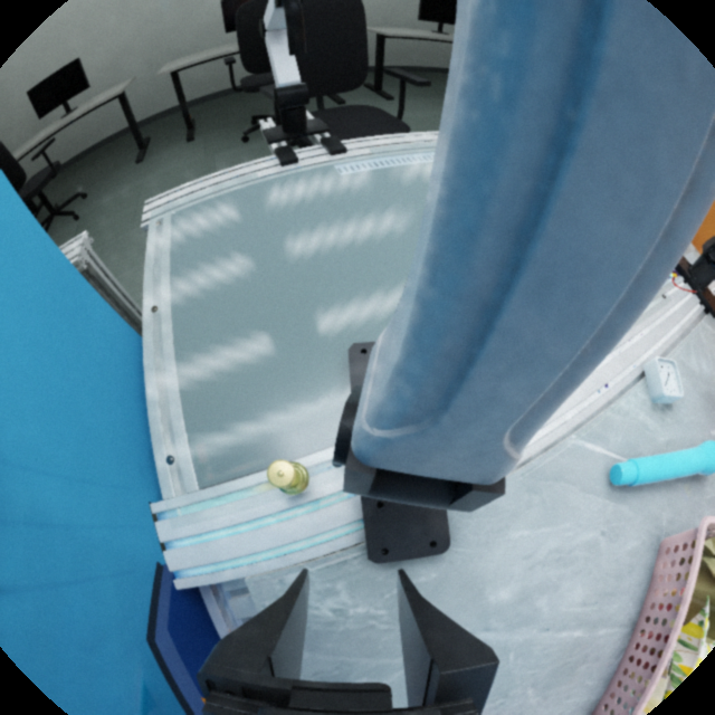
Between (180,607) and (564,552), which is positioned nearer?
(180,607)

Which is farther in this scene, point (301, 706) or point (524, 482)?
point (524, 482)

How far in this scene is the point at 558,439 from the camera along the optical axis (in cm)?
28.5

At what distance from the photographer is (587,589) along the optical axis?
20.1 centimetres

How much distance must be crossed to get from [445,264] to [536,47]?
35 mm

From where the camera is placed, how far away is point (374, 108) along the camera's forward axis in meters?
1.196

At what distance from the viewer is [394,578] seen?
22.2 centimetres

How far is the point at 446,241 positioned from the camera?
45 millimetres

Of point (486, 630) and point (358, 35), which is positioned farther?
point (358, 35)

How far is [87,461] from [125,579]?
0.098 m

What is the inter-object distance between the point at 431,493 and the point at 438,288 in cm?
11.0

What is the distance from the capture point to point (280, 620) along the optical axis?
9.0cm

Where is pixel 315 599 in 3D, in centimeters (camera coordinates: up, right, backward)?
(-20.4, -3.5, -21.2)

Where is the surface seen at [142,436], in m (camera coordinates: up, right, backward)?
(-0.086, -0.234, -0.282)

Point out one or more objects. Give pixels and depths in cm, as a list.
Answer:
- small brass knob (279, 472): 21.3 cm
- pink plastic basket (663, 546): 19.7 cm
- white square clock (667, 392): 27.1 cm
- blue toy microphone (654, 472): 22.0 cm

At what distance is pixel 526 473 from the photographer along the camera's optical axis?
0.853ft

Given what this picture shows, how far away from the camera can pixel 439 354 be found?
0.062 metres

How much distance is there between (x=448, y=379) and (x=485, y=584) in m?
0.264
